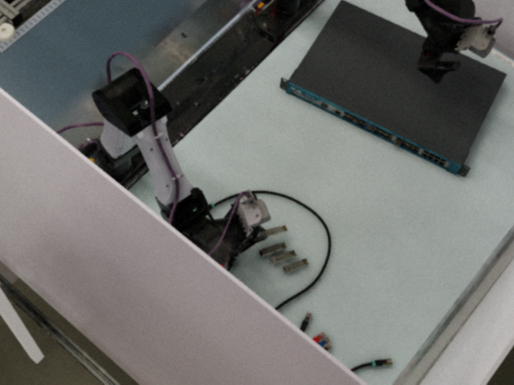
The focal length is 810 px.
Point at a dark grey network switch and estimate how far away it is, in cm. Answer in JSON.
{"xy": [381, 75], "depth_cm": 192.6}
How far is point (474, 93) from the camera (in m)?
1.91
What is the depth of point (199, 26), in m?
2.03
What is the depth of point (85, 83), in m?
1.95
